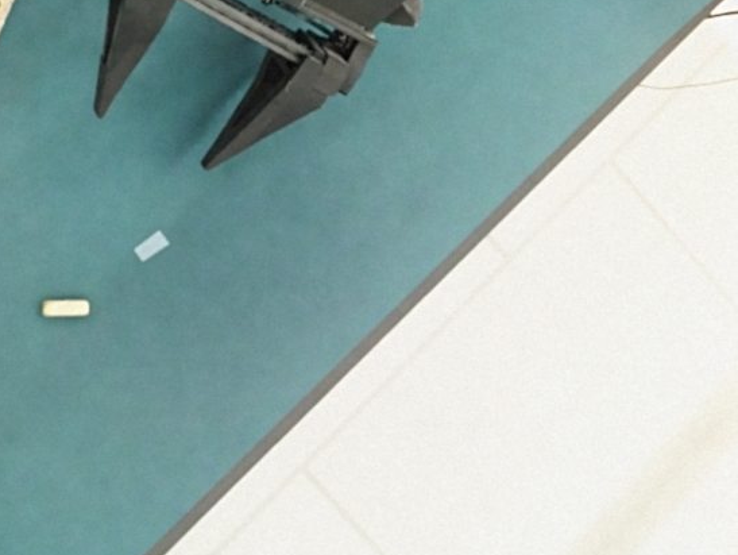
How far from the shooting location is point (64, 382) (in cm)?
90.7

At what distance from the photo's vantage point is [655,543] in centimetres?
182.3

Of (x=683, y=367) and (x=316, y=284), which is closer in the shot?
(x=316, y=284)

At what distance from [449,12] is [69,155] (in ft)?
0.830

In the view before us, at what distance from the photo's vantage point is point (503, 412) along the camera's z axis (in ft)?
5.844

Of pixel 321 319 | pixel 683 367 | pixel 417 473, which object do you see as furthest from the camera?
pixel 683 367

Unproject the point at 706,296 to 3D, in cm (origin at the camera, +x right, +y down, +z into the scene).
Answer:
(38.6, 2.2, 187.3)

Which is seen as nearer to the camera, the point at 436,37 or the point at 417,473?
the point at 436,37

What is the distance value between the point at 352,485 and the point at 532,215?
363 millimetres

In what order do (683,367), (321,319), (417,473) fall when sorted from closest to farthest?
(321,319) → (417,473) → (683,367)

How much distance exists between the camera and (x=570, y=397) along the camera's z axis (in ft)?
5.931

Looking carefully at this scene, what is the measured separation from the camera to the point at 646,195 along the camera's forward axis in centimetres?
186.2

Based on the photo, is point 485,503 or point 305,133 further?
point 485,503

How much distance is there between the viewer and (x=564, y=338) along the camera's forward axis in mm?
1813

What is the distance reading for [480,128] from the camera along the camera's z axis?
3.286ft

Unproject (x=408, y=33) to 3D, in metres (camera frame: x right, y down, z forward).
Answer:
(0.024, -0.149, 0.992)

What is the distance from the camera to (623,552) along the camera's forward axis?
71.27 inches

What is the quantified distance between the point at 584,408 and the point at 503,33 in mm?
867

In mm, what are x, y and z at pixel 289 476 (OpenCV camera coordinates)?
(-83, 208, 1699)

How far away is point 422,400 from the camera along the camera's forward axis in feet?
5.752

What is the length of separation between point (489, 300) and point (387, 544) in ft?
0.946

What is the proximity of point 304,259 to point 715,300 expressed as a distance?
1017 millimetres

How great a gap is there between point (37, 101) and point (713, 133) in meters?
1.143
